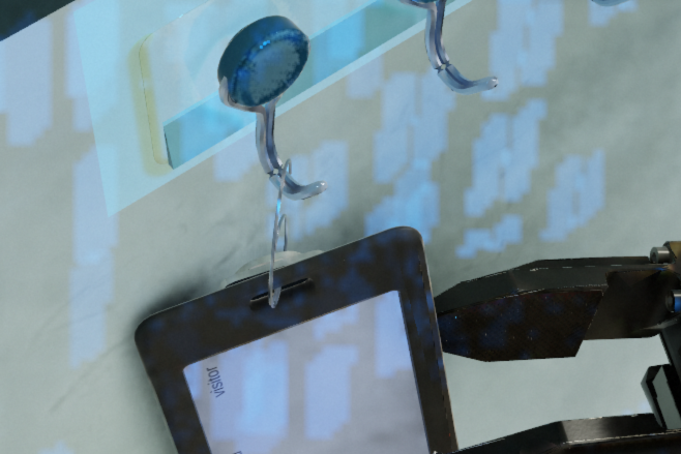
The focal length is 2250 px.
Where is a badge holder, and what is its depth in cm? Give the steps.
Position in the image: (329, 343)
Endpoints: (156, 400), (433, 298)
Size in the image = sqrt((433 - 156)^2 + (400 - 298)^2) = 295 px
True size ≈ 6.8 cm
Depth = focal length * true size / size in the image = 2250 * 6.8 / 295 = 51.9 cm
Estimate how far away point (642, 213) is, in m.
0.629
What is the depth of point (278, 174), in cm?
47.5
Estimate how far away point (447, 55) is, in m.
0.503
